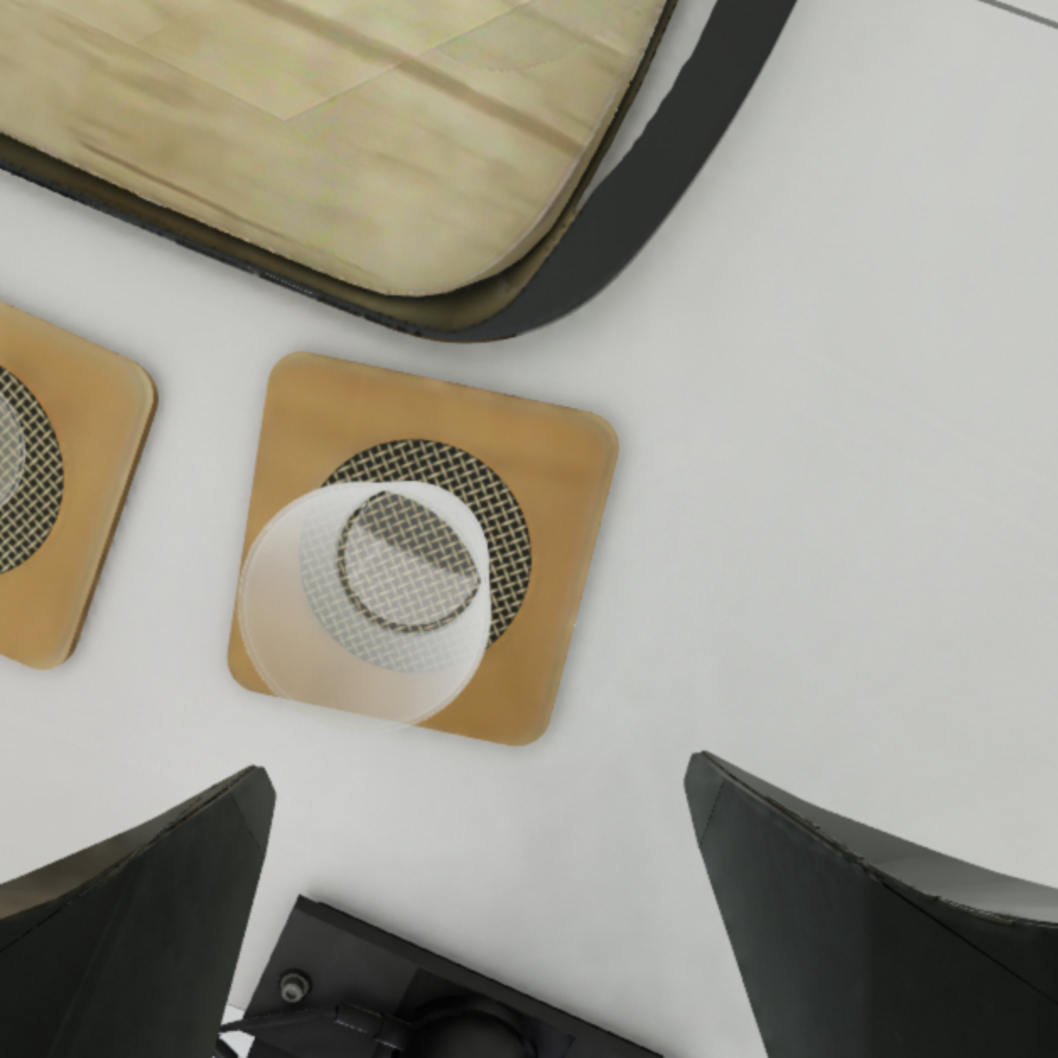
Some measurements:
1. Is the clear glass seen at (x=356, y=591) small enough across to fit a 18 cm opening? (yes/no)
yes
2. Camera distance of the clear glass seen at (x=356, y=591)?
approx. 30.7 cm
